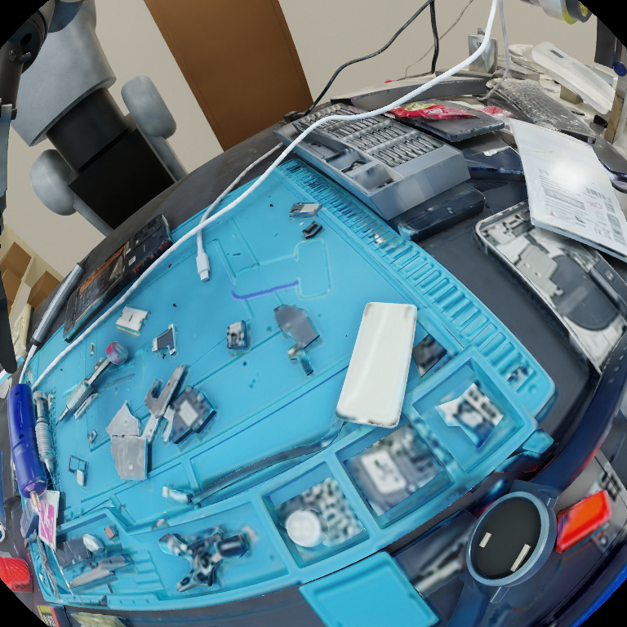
Input: Tell me the distance from the camera to the grey bit tray at (x=397, y=175). [cm]
Output: Depth: 16.3 centimetres.
Input: Is pixel (x=402, y=277) nearer to the point the photo was taken from than pixel (x=488, y=46)? Write 1 for yes and 0 for no.
Output: 1
Input: distance from camera to pixel (x=287, y=256)? [cm]
Output: Maybe 18.9 centimetres.
Input: Work out how far pixel (x=336, y=267) is from the camera's viewpoint. [cm]
Output: Roughly 17.3 centimetres.
Input: Quick one: depth of the dark blue smartwatch at (x=497, y=558)? [cm]
Output: Close to 5.7 centimetres.
Input: Estimate the camera's range to the white packet at (x=590, y=212). [cm]
Output: Maybe 11.9 centimetres.
Input: Give me the range from the camera to pixel (x=91, y=377). [cm]
Output: I'd say 17.0 centimetres.
Input: Depth of pixel (x=197, y=344) from the viewer? [cm]
Output: The camera is 17.1 centimetres from pixel (x=197, y=344).
